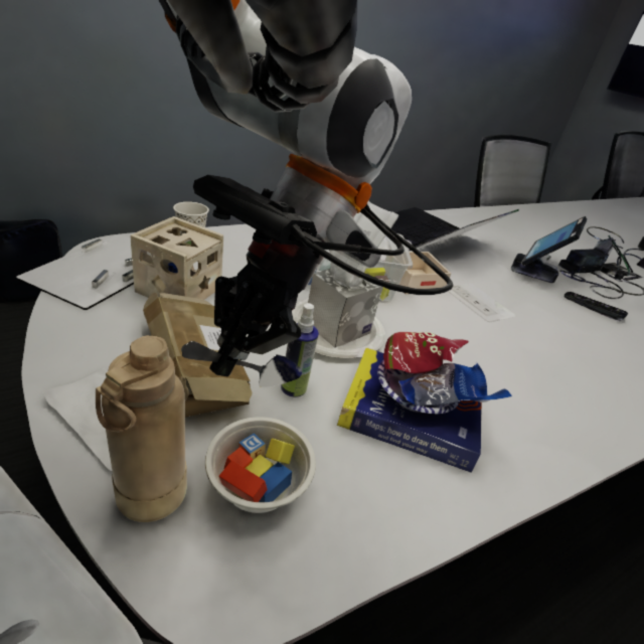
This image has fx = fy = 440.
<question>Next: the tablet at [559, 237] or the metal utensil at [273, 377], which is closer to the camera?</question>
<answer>Closer: the metal utensil</answer>
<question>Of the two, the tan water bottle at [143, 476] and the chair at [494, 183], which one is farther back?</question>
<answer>Farther: the chair</answer>
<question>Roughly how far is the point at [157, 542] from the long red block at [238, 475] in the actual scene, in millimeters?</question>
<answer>That's roughly 129 mm.</answer>
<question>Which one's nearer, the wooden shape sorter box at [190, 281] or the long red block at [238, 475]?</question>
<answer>The long red block, I think.</answer>
